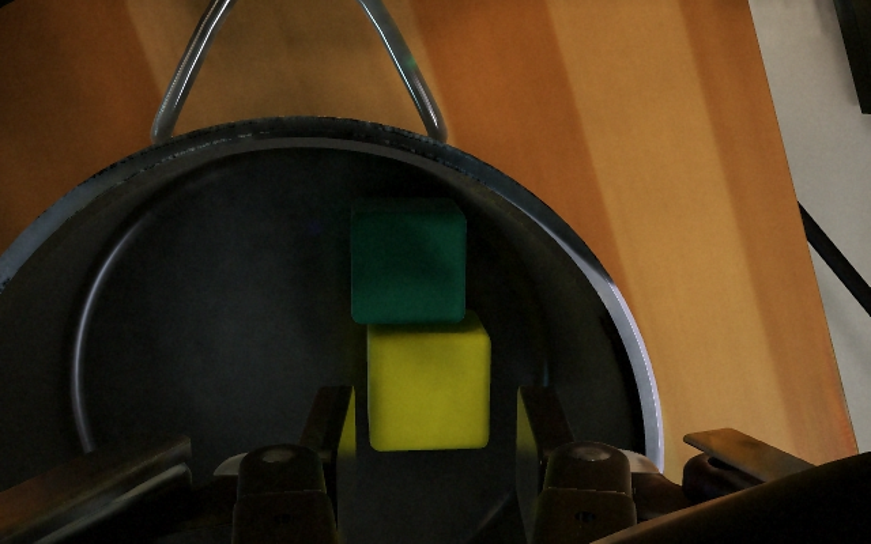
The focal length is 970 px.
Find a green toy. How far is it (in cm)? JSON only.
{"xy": [419, 289], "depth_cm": 20.3}
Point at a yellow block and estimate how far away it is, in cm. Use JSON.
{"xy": [428, 365], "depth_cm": 20.6}
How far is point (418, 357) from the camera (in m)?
0.206
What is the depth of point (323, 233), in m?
0.226
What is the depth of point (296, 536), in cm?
10.7
